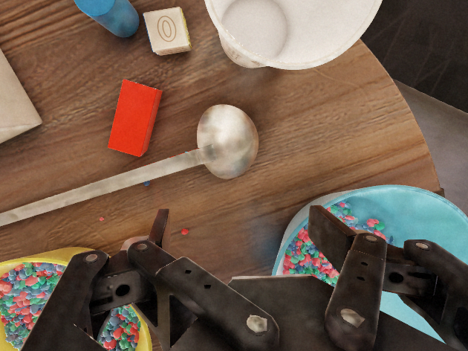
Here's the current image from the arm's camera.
What is the true 3D distance from the metal ladle @ [238, 151] to the small white block @ [166, 24]?
=> 4.5 in
How wide is the red block @ [131, 113], so I know how far to open the claw?
=> 1.3 in
need width of the small white block @ [166, 24]
=> 1.2 in
Before I go further, how long is the red block @ [131, 113]?
=> 2.3 in
